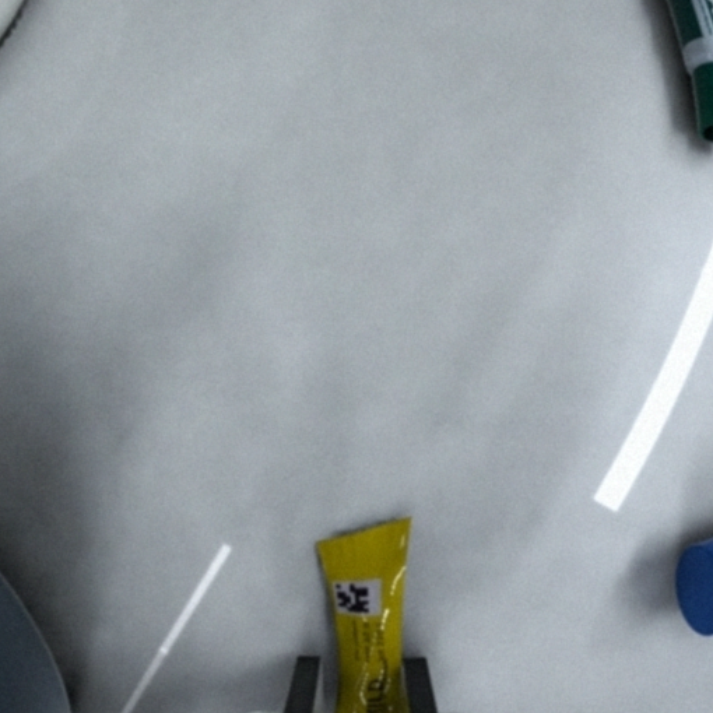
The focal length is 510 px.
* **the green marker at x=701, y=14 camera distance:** 11.7 centimeters.
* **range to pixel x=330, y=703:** 13.5 centimeters.
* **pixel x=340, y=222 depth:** 13.7 centimeters.
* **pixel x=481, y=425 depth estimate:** 13.5 centimeters.
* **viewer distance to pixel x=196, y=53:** 13.8 centimeters.
